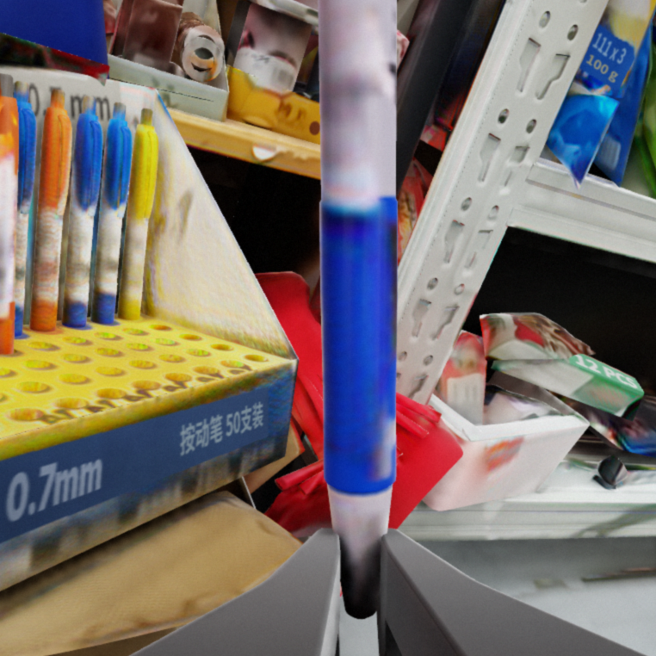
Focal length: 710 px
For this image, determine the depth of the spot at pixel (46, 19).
roughly 13.4 inches

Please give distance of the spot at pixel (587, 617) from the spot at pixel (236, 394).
roughly 34.8 inches

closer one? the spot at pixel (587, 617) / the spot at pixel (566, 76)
the spot at pixel (566, 76)

